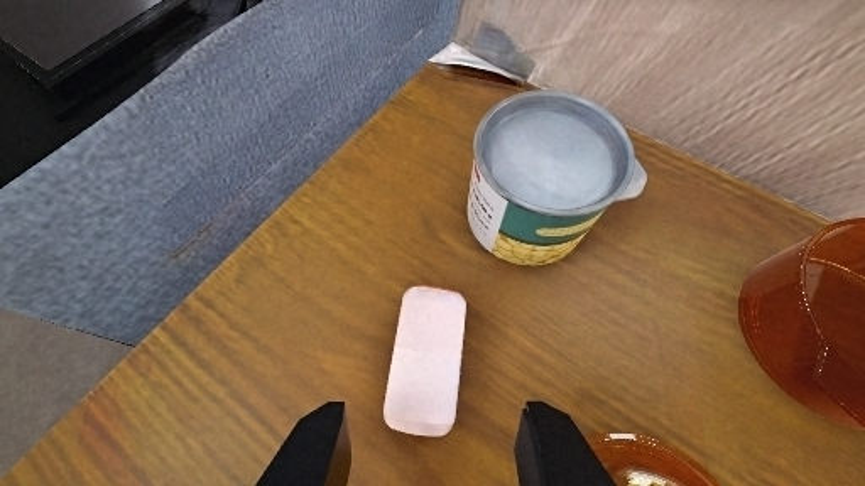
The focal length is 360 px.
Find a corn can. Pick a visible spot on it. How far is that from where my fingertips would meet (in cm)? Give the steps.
Where the fingertips would meet: pixel (432, 420), depth: about 10.8 cm
Corn can: pixel (524, 240), depth: about 16.2 cm
Forward = object depth - fingertip depth = 16.2 - 10.8 = 5.4 cm
Right of the fingertips: about 4.2 cm
Down from the fingertips: about -5.5 cm
Distance = sqrt(forward^2 + right^2 + down^2) = sqrt(5.4^2 + 4.2^2 + (-5.5)^2) = 8.8 cm
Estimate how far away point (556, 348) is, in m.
0.170
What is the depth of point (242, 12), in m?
0.256
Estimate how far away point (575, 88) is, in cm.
22.8
